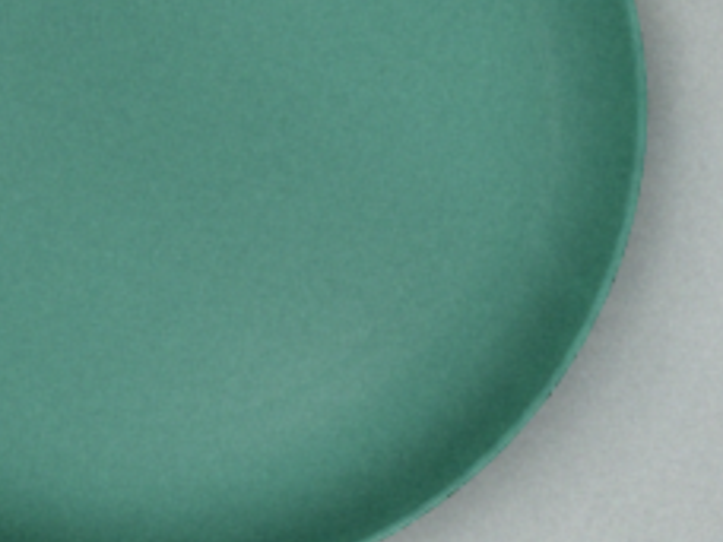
**Question:** How far does the camera sit from the green plate located at (169, 217) in mm?
**Answer:** 299

**Question:** Give the depth of pixel (670, 264) relative to the camera. Answer in mm.
**Answer:** 299

**Question:** Depth reading at pixel (432, 356) in mm?
**Answer:** 291

**Question:** What's the depth to pixel (661, 106) in mm?
**Answer:** 305

**Question:** From where this photo was taken, how far away is pixel (458, 530) in mm?
**Answer:** 291

